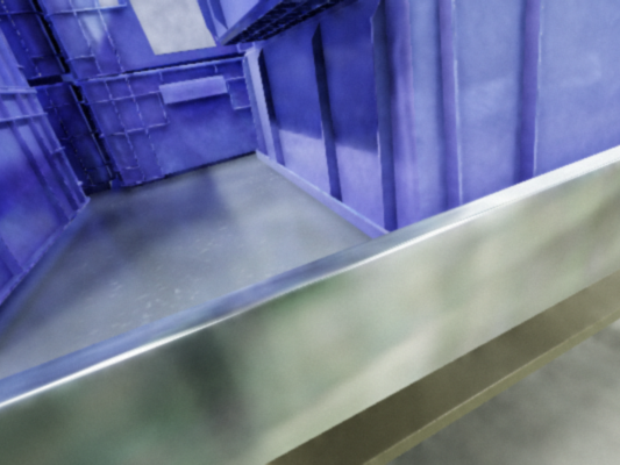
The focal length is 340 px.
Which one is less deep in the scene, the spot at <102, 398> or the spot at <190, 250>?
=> spot at <102, 398>
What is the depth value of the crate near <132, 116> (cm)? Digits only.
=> 55.6
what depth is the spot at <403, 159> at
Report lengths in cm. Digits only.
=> 23.1
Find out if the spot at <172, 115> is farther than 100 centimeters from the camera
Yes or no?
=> No.
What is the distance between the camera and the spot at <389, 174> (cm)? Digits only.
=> 24.4
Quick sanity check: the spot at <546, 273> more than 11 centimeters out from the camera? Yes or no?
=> Yes.
